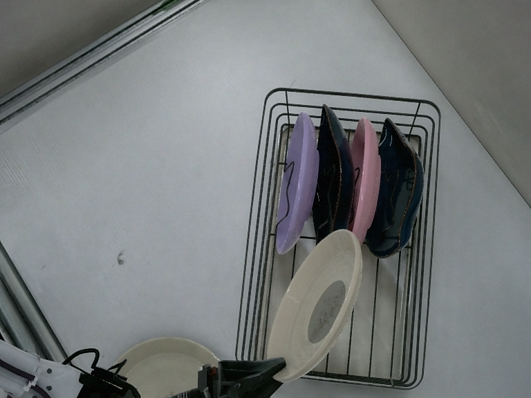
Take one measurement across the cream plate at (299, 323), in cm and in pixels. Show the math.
True span ≈ 19.7 cm
Edges: (279, 381), (353, 233)
Span in the image = √((353 - 279)² + (381 - 233)²) = 165 px
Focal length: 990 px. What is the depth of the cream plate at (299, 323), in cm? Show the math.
Depth = focal length × true span / span in the image = 990 × 19.7 / 165 = 118.2 cm
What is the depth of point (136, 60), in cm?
159.3
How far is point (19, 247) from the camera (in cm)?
151.8
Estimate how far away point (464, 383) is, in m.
1.420
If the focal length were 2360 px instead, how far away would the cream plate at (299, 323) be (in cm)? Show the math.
Depth = focal length × true span / span in the image = 2360 × 19.7 / 165 = 281.8 cm
